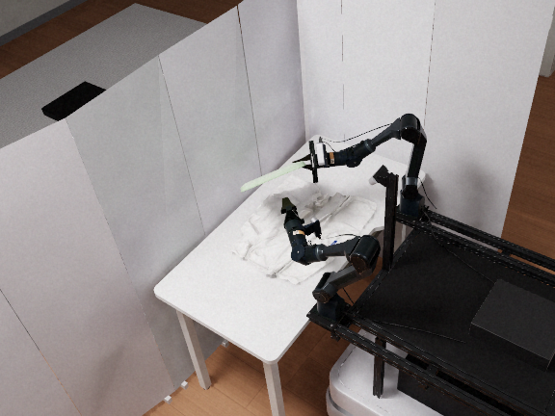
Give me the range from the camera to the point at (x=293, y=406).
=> 280 cm
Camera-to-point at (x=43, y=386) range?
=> 226 cm
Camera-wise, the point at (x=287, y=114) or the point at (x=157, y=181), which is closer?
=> The point at (x=157, y=181)
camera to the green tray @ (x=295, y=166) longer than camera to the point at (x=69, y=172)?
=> Yes
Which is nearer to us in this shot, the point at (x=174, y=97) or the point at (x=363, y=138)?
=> The point at (x=174, y=97)
